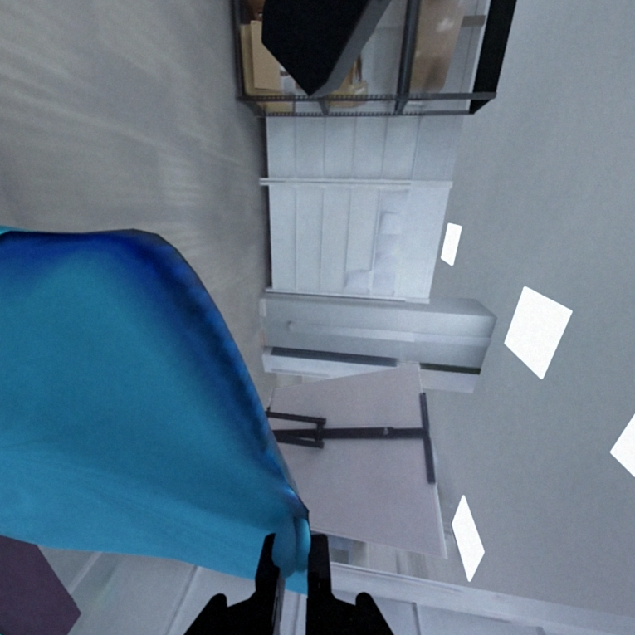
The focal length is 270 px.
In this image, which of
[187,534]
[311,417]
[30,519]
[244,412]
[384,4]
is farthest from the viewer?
[311,417]

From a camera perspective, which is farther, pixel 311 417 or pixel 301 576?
pixel 311 417

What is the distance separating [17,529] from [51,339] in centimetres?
27.0

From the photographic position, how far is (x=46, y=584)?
41.7cm

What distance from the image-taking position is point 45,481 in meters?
0.14

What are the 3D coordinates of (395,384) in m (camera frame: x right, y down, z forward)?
(0.268, 0.232, 0.914)

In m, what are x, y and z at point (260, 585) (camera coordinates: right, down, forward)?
(-0.020, 0.094, 0.093)

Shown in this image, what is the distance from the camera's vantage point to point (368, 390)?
0.96 m

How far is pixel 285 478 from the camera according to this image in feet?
0.28

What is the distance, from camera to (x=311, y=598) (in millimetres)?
87

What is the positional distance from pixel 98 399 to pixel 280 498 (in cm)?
6.8

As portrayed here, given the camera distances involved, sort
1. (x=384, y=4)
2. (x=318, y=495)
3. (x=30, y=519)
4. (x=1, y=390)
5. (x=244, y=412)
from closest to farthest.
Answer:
(x=384, y=4)
(x=244, y=412)
(x=1, y=390)
(x=30, y=519)
(x=318, y=495)

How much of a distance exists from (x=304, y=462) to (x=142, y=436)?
100.0cm

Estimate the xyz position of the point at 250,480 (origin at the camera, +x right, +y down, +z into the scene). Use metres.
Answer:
(-0.023, 0.056, 0.091)

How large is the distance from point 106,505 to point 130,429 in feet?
0.38

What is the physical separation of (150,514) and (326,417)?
908mm

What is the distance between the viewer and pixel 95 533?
19.1cm

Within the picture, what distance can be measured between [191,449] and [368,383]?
938mm

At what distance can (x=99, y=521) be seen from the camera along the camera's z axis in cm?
17.4

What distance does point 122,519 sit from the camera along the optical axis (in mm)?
166

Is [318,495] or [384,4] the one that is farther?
[318,495]

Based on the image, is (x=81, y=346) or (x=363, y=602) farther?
(x=363, y=602)

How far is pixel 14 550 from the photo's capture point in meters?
0.37
